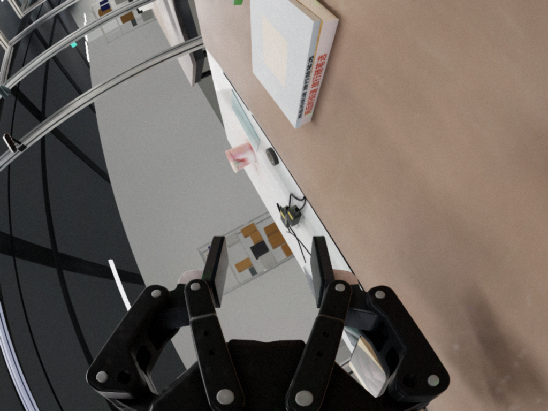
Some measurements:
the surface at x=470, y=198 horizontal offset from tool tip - Right by 20.2 centimetres
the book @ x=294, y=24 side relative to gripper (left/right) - Right
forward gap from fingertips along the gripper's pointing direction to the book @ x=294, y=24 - 24.1 centimetres
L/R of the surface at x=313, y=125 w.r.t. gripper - Right
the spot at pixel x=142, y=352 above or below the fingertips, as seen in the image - Below
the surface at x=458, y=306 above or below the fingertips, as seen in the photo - Below
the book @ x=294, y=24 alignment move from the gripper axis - Right by 2.9 centimetres / up by 15.7 centimetres
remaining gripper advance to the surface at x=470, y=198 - 6.7 centimetres
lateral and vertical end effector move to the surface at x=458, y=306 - Right by 26.6 centimetres / down by 17.3 centimetres
